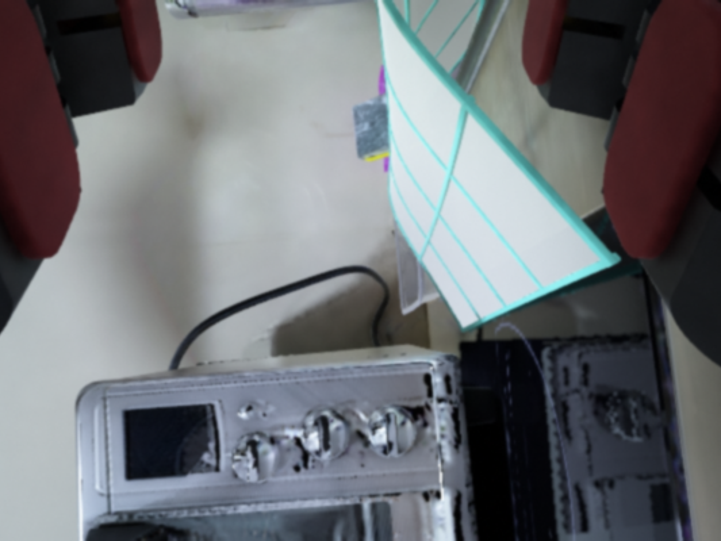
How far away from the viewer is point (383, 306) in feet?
2.421

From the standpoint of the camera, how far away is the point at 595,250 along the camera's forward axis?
187 millimetres

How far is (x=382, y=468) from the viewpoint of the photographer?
362mm

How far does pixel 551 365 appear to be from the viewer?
0.932 feet

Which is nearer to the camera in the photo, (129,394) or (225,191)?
(129,394)

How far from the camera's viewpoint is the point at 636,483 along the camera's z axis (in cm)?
20.4

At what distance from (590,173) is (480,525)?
0.357 metres

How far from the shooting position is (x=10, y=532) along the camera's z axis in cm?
72.7

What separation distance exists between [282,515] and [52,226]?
31.6 cm

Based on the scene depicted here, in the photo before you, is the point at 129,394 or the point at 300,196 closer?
the point at 129,394

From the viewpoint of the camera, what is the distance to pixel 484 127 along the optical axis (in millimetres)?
196

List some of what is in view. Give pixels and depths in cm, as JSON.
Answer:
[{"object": "black power cord", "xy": [263, 298], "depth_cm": 55.9}, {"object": "teal gridded panel", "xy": [460, 194], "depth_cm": 28.5}]

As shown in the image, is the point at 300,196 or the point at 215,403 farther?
the point at 300,196

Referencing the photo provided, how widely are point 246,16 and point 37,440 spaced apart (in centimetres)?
65.1

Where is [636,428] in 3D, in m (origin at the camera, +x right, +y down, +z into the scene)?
(0.097, 0.055, 0.202)

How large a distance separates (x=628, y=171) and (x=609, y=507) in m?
0.187

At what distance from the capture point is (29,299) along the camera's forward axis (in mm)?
764

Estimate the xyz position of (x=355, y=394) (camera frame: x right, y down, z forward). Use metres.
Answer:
(-0.004, 0.080, 0.366)
